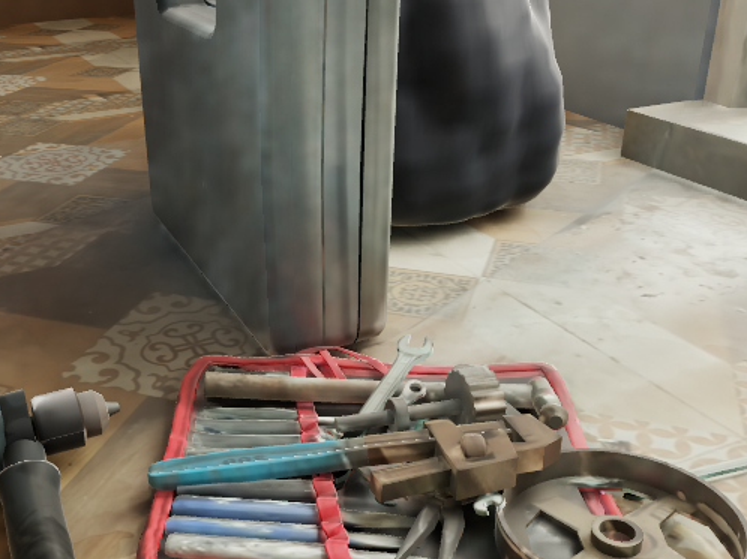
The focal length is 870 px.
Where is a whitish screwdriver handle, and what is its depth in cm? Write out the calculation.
Pixel: (299, 556)
Edges: (165, 544), (326, 556)
Apparent size = √((326 − 165)² + (556 − 544)²) = 161 px
True size ≈ 10.3 cm
Distance from the camera = focal length × true size / apparent size = 870 × 10.3 / 161 = 55.7 cm
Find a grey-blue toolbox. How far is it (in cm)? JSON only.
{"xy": [234, 185], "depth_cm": 78.7}
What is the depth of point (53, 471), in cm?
59.8
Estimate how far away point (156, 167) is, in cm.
106.4
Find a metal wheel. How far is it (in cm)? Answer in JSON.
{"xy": [575, 474], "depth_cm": 61.6}
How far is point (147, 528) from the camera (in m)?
0.580
